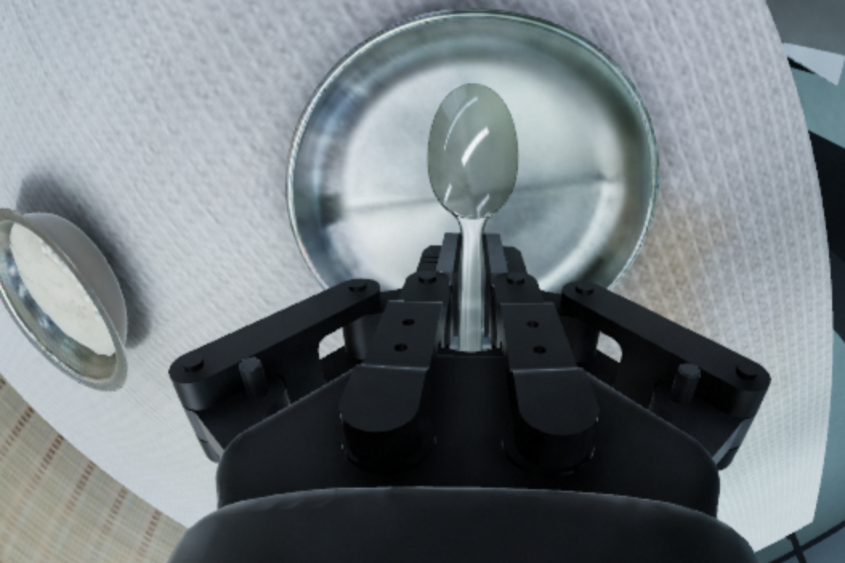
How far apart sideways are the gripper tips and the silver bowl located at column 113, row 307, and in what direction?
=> About 0.196 meters left.
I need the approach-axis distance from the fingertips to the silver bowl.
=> Roughly 0.007 meters.
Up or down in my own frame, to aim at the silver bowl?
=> Looks like down.
